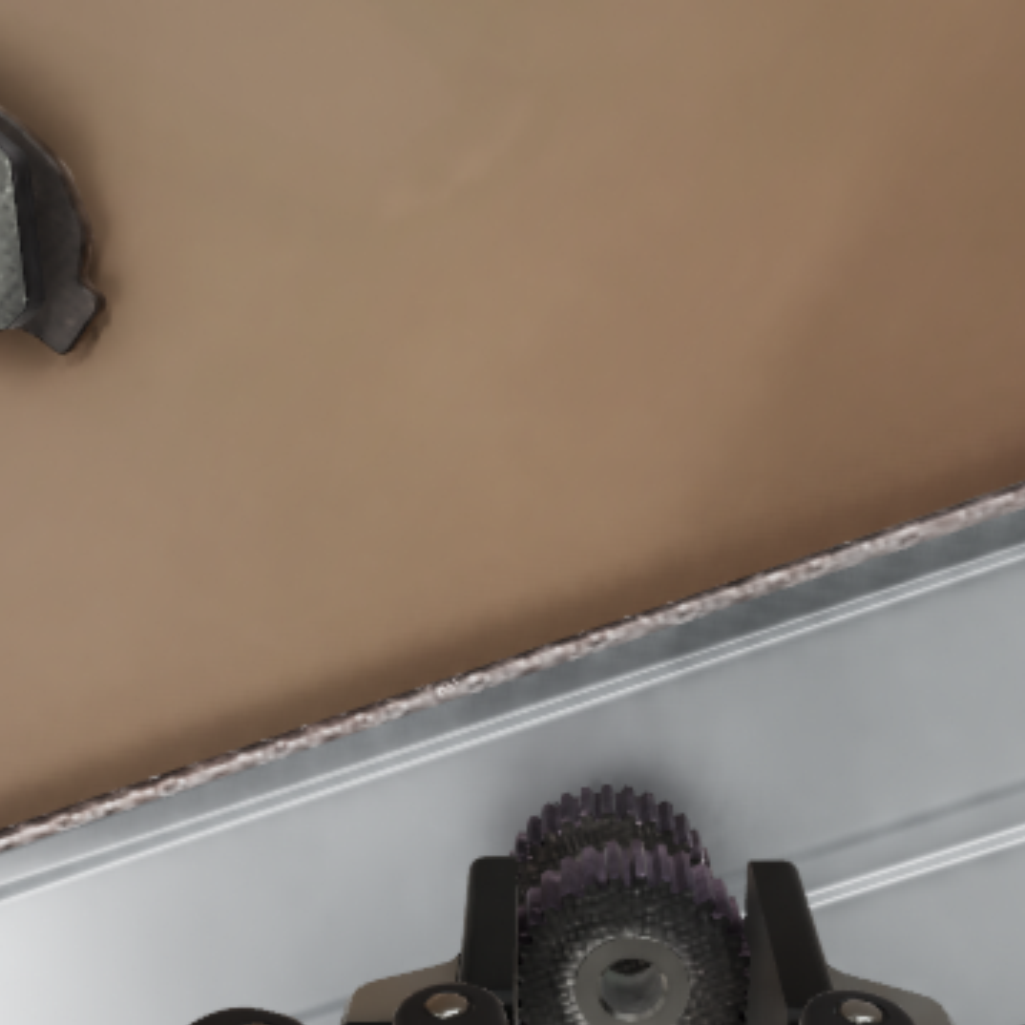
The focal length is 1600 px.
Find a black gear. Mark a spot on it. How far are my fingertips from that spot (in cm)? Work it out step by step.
Where the fingertips would meet: at (630, 932), depth ≈ 21.1 cm
Black gear: at (614, 1012), depth ≈ 20.7 cm
Ahead = object depth - fingertip depth = 20.7 - 21.1 = -0.4 cm
Right of the fingertips ≈ -0.2 cm
Down from the fingertips ≈ 1.0 cm
Distance = √(ahead² + right² + down²) = √((-0.4)² + (-0.2)² + 1.0²) = 1.1 cm
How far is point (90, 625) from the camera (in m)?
0.246
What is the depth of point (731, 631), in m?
0.243
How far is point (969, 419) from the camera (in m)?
0.238
